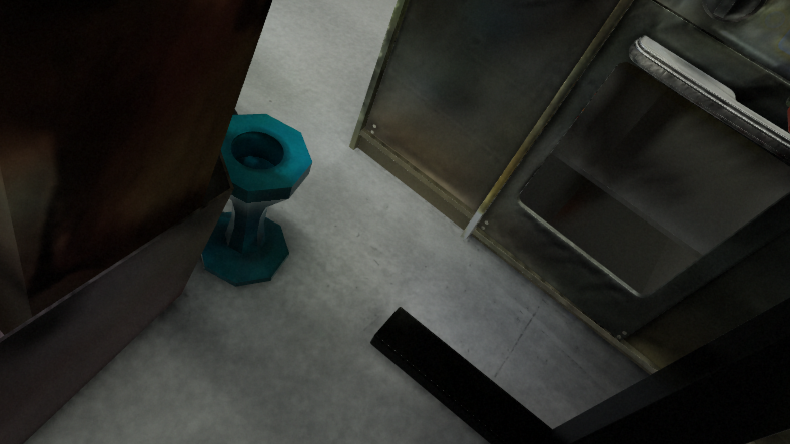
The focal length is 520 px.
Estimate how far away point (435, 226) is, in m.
0.937
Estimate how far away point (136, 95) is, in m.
0.341
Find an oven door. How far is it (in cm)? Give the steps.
Pixel: (666, 219)
Edge pixels: (592, 318), (767, 68)
Size in pixels = √((767 - 592)² + (318 - 68)²) = 305 px
Actual size ≈ 43.3 cm
Distance from the camera = focal length · actual size / size in pixels = 520 · 43.3 / 305 = 73.8 cm
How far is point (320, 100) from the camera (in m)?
1.056
